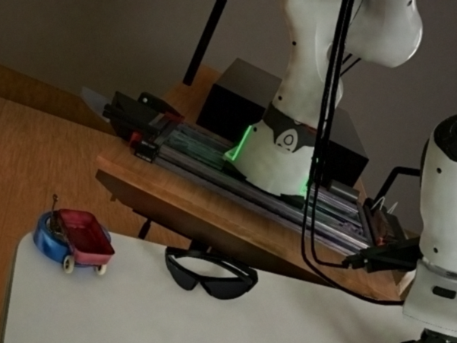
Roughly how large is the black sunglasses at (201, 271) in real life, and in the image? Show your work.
Physical size ≈ 13.0 cm
Endpoints: (165, 262), (254, 286)
Size in the image = √((254 − 165)² + (286 − 262)²) = 92 px
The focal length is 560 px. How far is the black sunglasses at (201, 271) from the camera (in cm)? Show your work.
Distance from the camera = focal length × physical size / size in the image = 560 × 13.0 / 92 = 79.1 cm
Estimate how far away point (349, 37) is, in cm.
94.9
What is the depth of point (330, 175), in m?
1.402
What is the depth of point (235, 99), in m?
1.365
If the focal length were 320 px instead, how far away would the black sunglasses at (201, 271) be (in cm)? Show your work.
Distance from the camera = focal length × physical size / size in the image = 320 × 13.0 / 92 = 45.2 cm
